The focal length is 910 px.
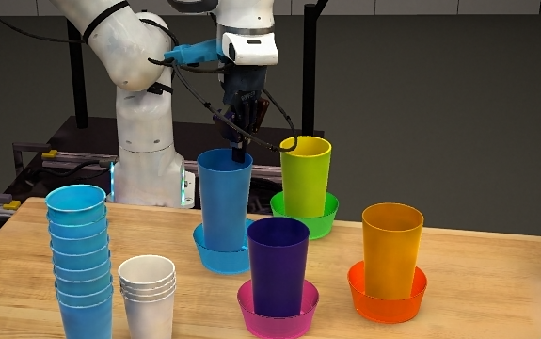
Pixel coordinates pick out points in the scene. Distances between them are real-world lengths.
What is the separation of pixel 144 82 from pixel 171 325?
545 mm

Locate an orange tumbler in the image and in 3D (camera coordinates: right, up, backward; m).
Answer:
[391, 239], at (0.171, -0.099, -1.287)

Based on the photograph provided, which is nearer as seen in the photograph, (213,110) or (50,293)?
(213,110)

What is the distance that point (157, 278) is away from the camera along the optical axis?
1.298 m

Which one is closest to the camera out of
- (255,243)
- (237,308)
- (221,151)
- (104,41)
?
(255,243)

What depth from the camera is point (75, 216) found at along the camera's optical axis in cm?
111.8

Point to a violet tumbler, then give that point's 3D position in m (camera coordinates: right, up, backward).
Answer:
(280, 266), at (0.014, -0.132, -1.254)

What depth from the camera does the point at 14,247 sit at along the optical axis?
1547 millimetres

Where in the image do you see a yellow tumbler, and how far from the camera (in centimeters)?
(309,143), 159.0 centimeters

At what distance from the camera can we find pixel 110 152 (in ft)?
7.106

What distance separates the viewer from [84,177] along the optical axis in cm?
200.1

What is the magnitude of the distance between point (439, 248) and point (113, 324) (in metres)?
0.567

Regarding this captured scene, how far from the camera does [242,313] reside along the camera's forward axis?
1.370m

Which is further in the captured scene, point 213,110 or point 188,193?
point 188,193

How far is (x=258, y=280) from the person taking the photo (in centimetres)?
127.9

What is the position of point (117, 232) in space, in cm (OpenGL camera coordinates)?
(-26.8, -10.9, -159.7)

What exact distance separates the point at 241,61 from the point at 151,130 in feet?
1.648

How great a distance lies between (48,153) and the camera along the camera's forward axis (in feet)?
6.769

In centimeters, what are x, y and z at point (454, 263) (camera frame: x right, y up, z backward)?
(30.4, -15.4, -150.5)

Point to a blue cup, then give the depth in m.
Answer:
[96,225], 1.138 m

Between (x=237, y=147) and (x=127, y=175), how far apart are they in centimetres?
45.5
